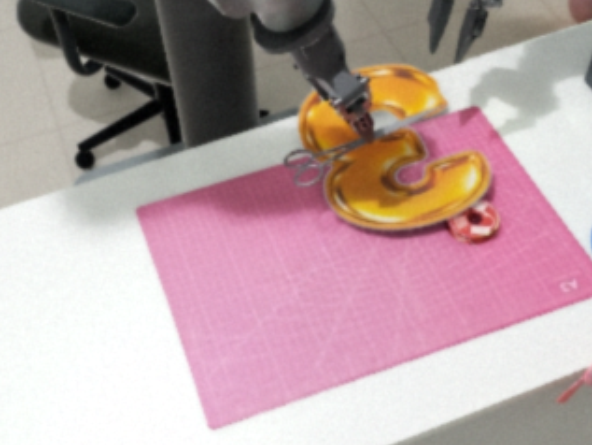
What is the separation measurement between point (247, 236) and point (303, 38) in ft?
0.940

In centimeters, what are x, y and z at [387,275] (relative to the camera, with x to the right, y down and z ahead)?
(10.0, 5.8, 91.2)

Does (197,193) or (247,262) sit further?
(197,193)

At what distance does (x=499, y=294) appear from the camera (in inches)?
35.14

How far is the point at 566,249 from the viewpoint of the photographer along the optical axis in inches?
36.45

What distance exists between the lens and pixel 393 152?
1019mm

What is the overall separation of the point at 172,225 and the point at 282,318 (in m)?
0.183

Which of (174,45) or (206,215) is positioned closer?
(206,215)

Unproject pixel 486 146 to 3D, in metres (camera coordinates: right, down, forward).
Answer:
(0.232, -0.092, 1.025)

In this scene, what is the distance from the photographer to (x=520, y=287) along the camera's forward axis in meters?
0.897

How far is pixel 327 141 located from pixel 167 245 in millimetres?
243

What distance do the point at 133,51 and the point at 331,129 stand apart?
0.723 metres

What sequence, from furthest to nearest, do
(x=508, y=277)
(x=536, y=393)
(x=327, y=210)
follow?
(x=327, y=210)
(x=508, y=277)
(x=536, y=393)

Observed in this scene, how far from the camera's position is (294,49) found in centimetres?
74.1

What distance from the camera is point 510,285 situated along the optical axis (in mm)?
899

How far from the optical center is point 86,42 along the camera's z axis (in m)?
1.669

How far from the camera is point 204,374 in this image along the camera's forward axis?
84.4 cm
